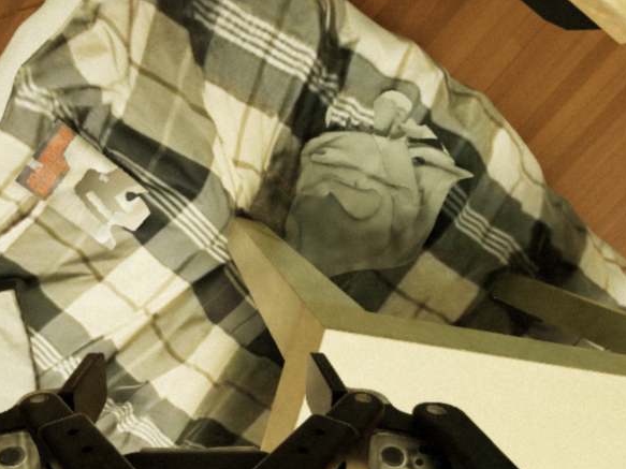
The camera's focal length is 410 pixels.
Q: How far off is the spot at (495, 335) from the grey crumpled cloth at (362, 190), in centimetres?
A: 26.3
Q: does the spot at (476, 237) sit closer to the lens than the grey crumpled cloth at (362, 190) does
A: no
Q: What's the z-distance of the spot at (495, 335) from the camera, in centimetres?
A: 34.1
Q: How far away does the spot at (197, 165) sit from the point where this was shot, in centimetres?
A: 59.4
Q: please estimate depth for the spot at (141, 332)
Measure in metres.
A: 0.590
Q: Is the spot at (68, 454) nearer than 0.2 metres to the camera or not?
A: yes
